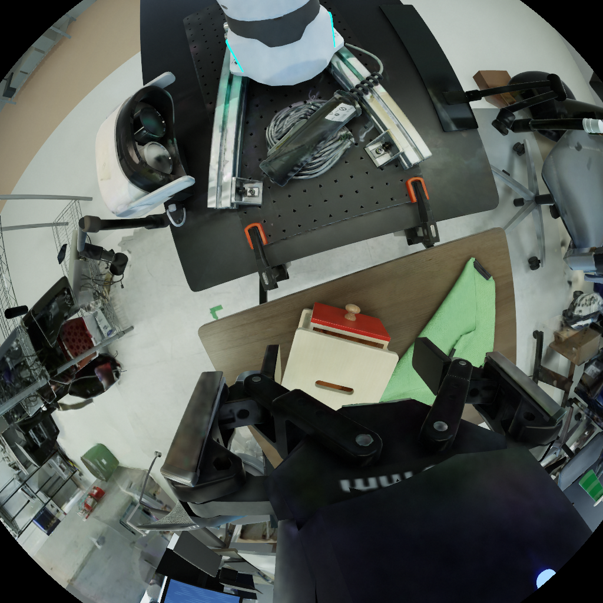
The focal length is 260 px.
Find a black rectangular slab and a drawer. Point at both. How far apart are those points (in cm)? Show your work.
Black rectangular slab: at (433, 77), depth: about 28.9 cm
Drawer: at (338, 322), depth: about 34.9 cm
Offset across the image: about 46.5 cm
Depth offset = 34.9 - 28.9 = 6.0 cm
Straight-line distance = sqrt(offset across the image^2 + depth offset^2) = sqrt(46.5^2 + 6.0^2) = 46.9 cm
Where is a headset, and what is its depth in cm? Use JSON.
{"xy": [145, 181], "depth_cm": 23.2}
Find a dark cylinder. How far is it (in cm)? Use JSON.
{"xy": [302, 138], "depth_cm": 30.3}
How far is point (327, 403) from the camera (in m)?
0.358
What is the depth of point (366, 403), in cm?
9.3
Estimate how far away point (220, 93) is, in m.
0.301
